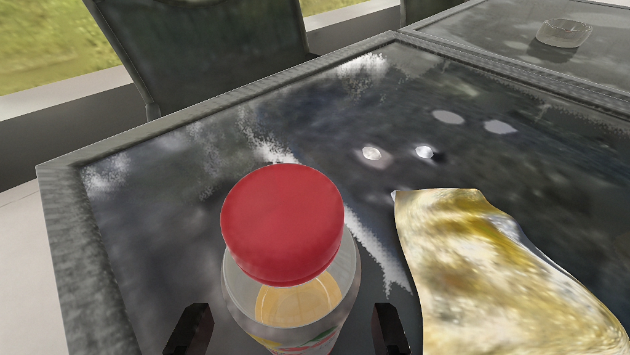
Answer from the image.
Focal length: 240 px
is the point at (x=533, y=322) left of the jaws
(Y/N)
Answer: N.
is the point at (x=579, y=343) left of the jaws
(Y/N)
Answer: N.
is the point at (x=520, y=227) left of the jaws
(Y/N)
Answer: N.
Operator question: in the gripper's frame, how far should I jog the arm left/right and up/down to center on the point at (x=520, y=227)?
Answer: 23.2 centimetres to the right; 7.0 centimetres down.
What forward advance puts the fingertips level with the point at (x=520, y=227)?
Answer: 13.9 centimetres.
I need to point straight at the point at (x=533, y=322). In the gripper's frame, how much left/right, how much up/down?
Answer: 18.6 centimetres to the right; 9.4 centimetres down.
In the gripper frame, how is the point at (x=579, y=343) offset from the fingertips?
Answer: 21.1 centimetres to the right; 9.6 centimetres down; 3.7 centimetres forward.
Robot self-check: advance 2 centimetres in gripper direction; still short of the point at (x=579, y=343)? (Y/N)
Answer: Y.
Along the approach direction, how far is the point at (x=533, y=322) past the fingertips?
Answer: 5.1 centimetres.
